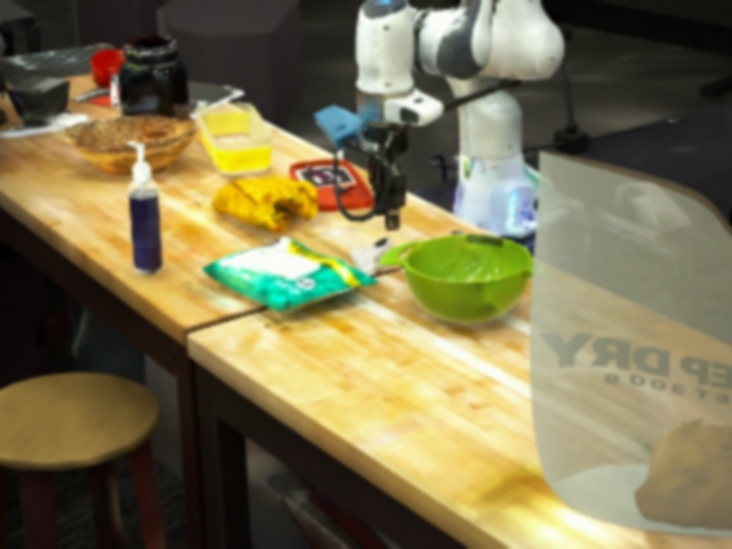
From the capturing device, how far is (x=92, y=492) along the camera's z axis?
9.926 feet

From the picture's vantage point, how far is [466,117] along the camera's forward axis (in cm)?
281.9

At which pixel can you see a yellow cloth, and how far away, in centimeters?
(250, 204), 269.4 centimeters

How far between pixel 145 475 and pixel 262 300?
0.518 meters

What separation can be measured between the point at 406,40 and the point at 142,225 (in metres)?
0.507

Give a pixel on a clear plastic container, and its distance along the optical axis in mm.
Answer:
(231,149), 2951 mm

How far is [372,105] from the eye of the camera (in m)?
2.450

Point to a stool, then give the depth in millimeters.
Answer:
[63,418], 2780 millimeters

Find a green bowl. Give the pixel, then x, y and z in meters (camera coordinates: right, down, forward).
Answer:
[452,284], at (0.124, 0.015, 2.298)

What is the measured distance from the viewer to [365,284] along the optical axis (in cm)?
245.6

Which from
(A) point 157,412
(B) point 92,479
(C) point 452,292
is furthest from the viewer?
(B) point 92,479

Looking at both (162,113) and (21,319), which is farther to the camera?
(21,319)

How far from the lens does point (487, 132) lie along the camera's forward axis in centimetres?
280.5

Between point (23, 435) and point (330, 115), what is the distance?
77.2cm

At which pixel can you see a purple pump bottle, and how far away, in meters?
[151, 233], 2.538 meters

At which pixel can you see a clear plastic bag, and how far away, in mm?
(685,437), 1807 mm

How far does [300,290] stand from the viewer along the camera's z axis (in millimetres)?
2408

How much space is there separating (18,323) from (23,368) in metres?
0.128

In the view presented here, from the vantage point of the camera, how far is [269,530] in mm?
3681

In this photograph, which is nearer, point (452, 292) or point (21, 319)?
point (452, 292)

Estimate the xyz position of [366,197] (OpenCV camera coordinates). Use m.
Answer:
(0.002, -0.137, 2.868)

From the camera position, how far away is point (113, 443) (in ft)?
8.841

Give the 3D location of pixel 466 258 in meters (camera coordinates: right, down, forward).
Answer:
(0.154, -0.025, 2.472)
